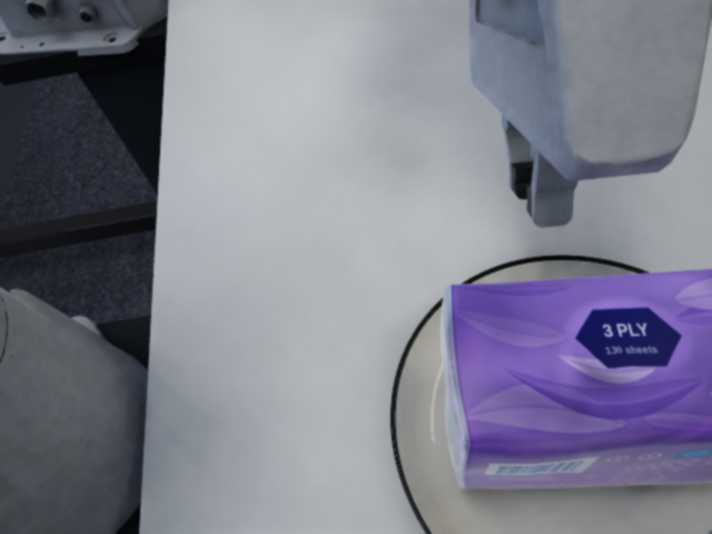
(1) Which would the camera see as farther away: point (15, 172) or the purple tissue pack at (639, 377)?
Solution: point (15, 172)
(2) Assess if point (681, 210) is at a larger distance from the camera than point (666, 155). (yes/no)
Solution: yes
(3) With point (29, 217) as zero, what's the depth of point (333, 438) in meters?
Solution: around -1.147 m
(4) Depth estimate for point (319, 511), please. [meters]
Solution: around 0.287 m
